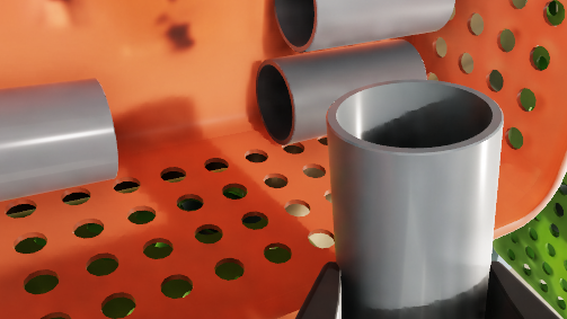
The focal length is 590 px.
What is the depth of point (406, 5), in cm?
19.9
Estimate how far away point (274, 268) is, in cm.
16.4
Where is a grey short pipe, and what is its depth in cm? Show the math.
Location: (389, 226)
Edges: (335, 241), (492, 241)
Span in the image = 492 − 335 = 157 px
Real span ≈ 2.8 cm
Depth = focal length × real span / span in the image = 590 × 2.8 / 157 = 10.5 cm
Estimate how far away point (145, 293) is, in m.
0.150
